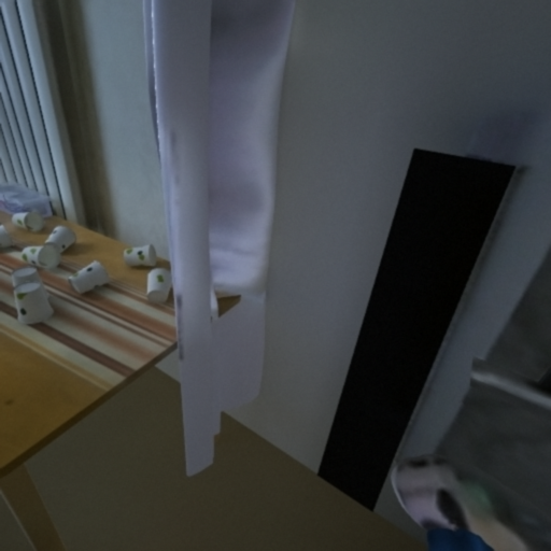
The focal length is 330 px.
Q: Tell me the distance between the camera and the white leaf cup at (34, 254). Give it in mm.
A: Roughly 970 millimeters.
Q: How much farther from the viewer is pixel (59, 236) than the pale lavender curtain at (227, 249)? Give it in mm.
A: Roughly 164 millimeters.
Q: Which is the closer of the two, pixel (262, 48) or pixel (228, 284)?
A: Pixel (262, 48).
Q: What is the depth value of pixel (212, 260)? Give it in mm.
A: Roughly 915 millimeters.
